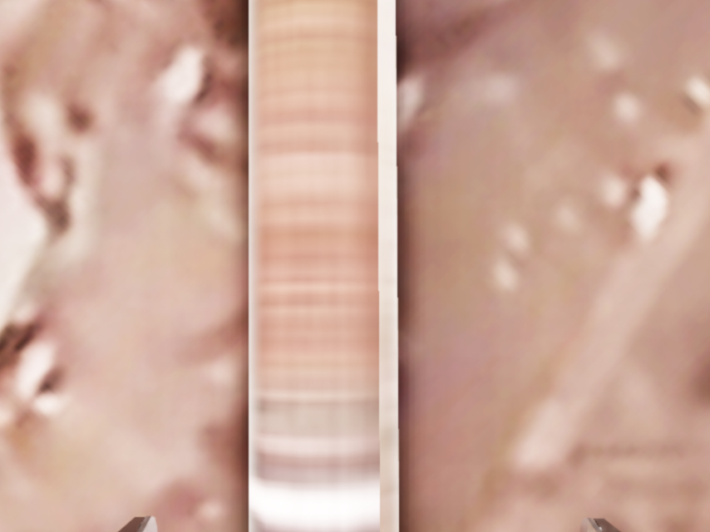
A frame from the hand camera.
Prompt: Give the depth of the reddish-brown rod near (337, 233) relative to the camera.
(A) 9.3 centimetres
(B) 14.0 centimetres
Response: (B)

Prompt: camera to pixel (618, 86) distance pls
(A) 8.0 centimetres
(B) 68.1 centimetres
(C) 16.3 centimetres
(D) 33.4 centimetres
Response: (C)

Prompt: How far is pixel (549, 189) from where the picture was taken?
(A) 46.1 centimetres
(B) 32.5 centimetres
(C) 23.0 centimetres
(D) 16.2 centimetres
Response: (D)

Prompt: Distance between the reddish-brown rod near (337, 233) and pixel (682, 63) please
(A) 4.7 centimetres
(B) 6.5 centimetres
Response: (B)

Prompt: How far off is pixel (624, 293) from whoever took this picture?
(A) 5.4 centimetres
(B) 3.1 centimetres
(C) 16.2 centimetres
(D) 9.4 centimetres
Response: (C)

